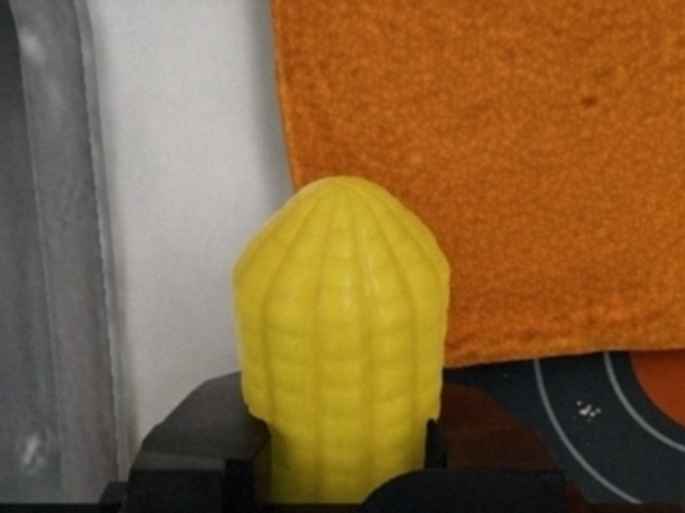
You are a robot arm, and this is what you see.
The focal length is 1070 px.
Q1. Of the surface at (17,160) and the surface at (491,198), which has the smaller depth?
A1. The surface at (491,198)

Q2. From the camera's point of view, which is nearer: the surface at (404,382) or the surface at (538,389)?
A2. The surface at (404,382)

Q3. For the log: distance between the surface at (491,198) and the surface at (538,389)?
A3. 47 mm

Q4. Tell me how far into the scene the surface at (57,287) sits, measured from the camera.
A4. 212 mm

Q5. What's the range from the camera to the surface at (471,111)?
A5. 193 mm

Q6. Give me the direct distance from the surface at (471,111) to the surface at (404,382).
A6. 60 mm

